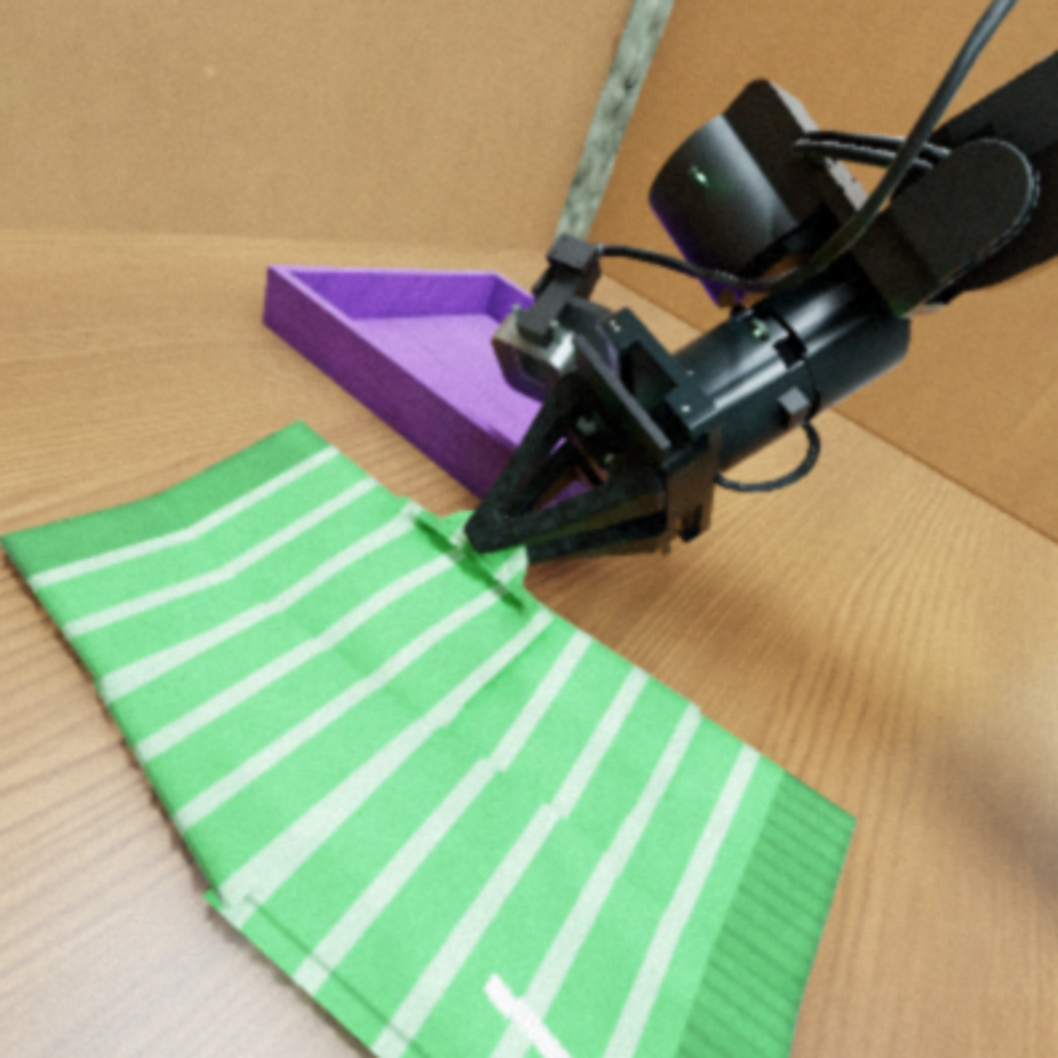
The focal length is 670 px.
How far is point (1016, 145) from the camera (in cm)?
21.4
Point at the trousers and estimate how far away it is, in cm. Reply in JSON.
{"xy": [252, 655], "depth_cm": 23.5}
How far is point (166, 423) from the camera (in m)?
0.33
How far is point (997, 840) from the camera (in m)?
0.32
